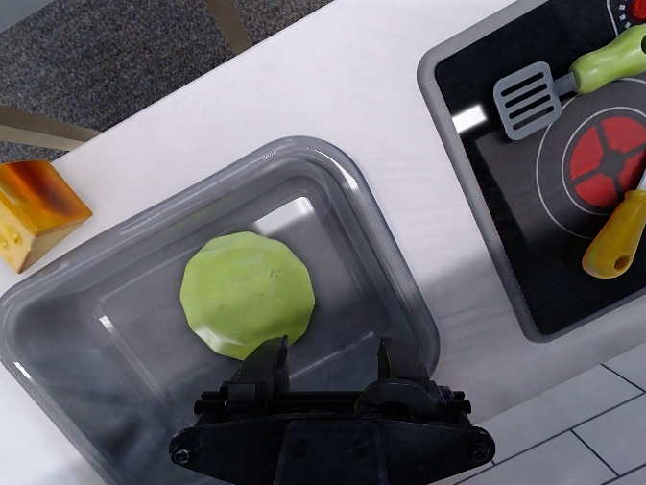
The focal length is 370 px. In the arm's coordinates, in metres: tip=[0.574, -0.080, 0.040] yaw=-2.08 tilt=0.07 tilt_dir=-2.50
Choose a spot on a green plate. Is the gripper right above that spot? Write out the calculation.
Green plate: pixel (222, 290)
Going straight down, the gripper lands at: (325, 291)
Offset right in the picture ~ -0.078 m
Offset up in the picture ~ 0.003 m
Picture right, in the arm's axes = (cos(yaw), sin(yaw)) = (cos(-2.08), sin(-2.08)) = (-0.487, -0.873)
Picture up, in the arm's axes = (-sin(yaw), cos(yaw)) = (0.873, -0.487)
Move = offset right * picture right + offset up * picture up = -0.078 * (-0.487, -0.873) + 0.003 * (0.873, -0.487) = (0.041, 0.067) m
New position = tip + move = (0.574, -0.080) + (0.041, 0.067) = (0.615, -0.013) m
Length of the move = sqrt(0.041**2 + 0.067**2) = 0.079 m
Lined up (within 0.02 m)? 0.079 >= 0.02, so no
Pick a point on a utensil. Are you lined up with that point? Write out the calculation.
Utensil: pixel (626, 226)
Going straight down, the gripper lands at: (325, 291)
Offset right in the picture ~ 0.168 m
Offset up in the picture ~ 0.057 m
Picture right, in the arm's axes = (cos(yaw), sin(yaw)) = (cos(-2.08), sin(-2.08)) = (-0.487, -0.873)
Picture up, in the arm's axes = (-sin(yaw), cos(yaw)) = (0.873, -0.487)
Move = offset right * picture right + offset up * picture up = 0.168 * (-0.487, -0.873) + 0.057 * (0.873, -0.487) = (-0.032, -0.174) m
New position = tip + move = (0.574, -0.080) + (-0.032, -0.174) = (0.542, -0.254) m
Length of the move = sqrt((-0.032)**2 + (-0.174)**2) = 0.177 m
Lined up (within 0.02 m)? 0.177 >= 0.02, so no
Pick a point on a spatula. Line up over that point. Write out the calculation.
Spatula: pixel (640, 54)
Going straight down, the gripper lands at: (325, 291)
Offset right in the picture ~ 0.157 m
Offset up in the picture ~ 0.145 m
Picture right, in the arm's axes = (cos(yaw), sin(yaw)) = (cos(-2.08), sin(-2.08)) = (-0.487, -0.873)
Picture up, in the arm's axes = (-sin(yaw), cos(yaw)) = (0.873, -0.487)
Move = offset right * picture right + offset up * picture up = 0.157 * (-0.487, -0.873) + 0.145 * (0.873, -0.487) = (0.050, -0.208) m
New position = tip + move = (0.574, -0.080) + (0.050, -0.208) = (0.624, -0.288) m
Length of the move = sqrt(0.050**2 + (-0.208)**2) = 0.214 m
Already lined up (within 0.02 m)? 0.214 >= 0.02, so no
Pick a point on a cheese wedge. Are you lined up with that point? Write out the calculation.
Cheese wedge: pixel (34, 211)
Going straight down, the gripper lands at: (325, 291)
Offset right in the picture ~ -0.142 m
Offset up in the picture ~ 0.068 m
Picture right, in the arm's axes = (cos(yaw), sin(yaw)) = (cos(-2.08), sin(-2.08)) = (-0.487, -0.873)
Picture up, in the arm's axes = (-sin(yaw), cos(yaw)) = (0.873, -0.487)
Move = offset right * picture right + offset up * picture up = -0.142 * (-0.487, -0.873) + 0.068 * (0.873, -0.487) = (0.129, 0.091) m
New position = tip + move = (0.574, -0.080) + (0.129, 0.091) = (0.703, 0.011) m
Length of the move = sqrt(0.129**2 + 0.091**2) = 0.158 m
Lined up (within 0.02 m)? 0.158 >= 0.02, so no
